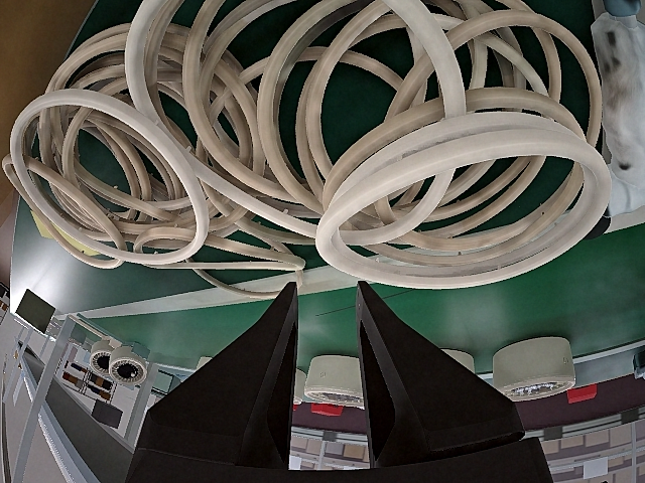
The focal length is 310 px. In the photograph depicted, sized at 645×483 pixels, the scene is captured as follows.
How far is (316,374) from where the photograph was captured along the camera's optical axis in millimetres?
524

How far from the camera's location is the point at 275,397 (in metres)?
0.09

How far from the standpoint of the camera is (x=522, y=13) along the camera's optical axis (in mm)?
78

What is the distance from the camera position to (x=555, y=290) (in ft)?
0.92

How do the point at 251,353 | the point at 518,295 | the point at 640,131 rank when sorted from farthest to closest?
the point at 518,295 > the point at 640,131 > the point at 251,353

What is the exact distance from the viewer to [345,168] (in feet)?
0.39

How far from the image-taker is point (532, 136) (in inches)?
2.68

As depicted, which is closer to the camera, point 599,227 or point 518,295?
point 599,227

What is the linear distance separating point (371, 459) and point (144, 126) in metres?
0.15

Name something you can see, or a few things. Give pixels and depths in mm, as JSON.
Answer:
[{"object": "off-white coil", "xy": [470, 153], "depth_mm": 73}]

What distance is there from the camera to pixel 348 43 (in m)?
0.10

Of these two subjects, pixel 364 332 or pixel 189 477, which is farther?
pixel 364 332

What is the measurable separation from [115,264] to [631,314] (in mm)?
648

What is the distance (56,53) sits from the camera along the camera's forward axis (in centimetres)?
14.1

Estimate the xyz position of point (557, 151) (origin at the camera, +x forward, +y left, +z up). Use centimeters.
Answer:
(6.8, -6.7, 2.6)

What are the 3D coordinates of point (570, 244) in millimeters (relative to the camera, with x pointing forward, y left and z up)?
(129, -132, -1)

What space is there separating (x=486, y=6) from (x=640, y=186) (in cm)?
14.6

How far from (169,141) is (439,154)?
0.11 meters
